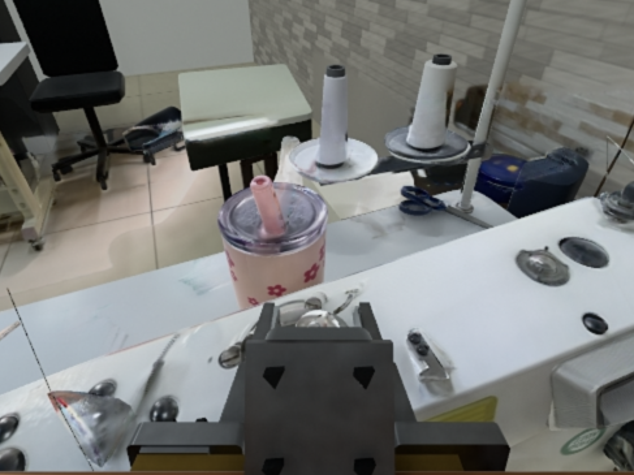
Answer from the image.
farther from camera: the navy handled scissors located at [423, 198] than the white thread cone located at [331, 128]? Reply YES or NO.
YES
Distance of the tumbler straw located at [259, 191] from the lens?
Around 10.3 inches
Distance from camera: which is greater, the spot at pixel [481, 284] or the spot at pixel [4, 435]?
The spot at pixel [481, 284]
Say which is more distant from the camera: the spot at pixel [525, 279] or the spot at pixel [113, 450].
The spot at pixel [525, 279]
